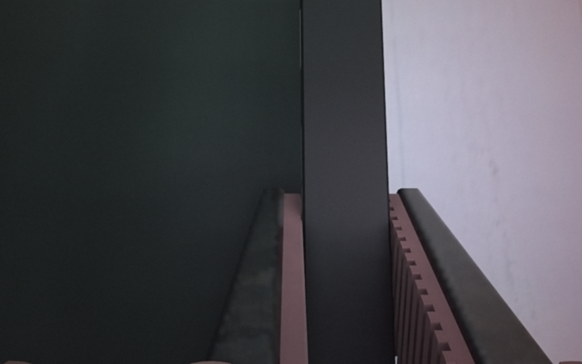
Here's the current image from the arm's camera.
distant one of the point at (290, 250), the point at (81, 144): point at (81, 144)
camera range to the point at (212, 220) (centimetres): 13.8
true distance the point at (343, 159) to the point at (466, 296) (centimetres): 3.5
